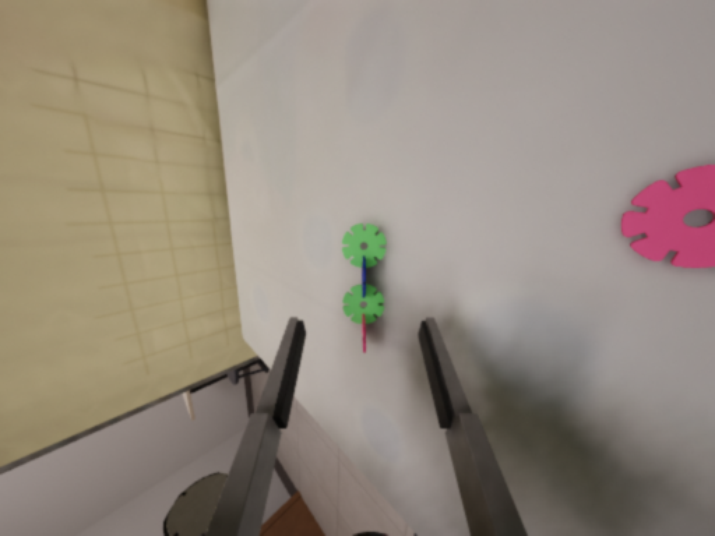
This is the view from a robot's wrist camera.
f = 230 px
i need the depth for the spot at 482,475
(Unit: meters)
0.068 meters
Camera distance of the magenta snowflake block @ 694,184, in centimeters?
7.3 centimeters
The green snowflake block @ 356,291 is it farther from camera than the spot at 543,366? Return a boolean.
true
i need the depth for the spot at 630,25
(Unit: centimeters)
7.8 centimeters
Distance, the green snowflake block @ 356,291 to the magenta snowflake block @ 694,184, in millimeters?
154 millimeters
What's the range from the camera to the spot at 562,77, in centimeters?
9.2 centimeters
